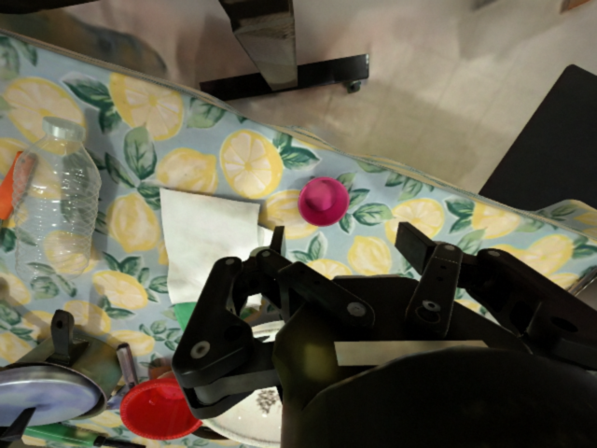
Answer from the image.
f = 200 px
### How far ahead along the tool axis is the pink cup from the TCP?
99 mm

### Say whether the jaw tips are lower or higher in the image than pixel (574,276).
Higher

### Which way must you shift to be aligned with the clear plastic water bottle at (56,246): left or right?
Left

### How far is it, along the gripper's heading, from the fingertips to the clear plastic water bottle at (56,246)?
46 mm

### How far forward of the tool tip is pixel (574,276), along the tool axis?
108 mm

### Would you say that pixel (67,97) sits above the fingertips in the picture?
Yes

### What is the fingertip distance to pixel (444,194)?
190 mm

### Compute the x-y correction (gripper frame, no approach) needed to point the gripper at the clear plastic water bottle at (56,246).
Left by 305 mm, down by 44 mm

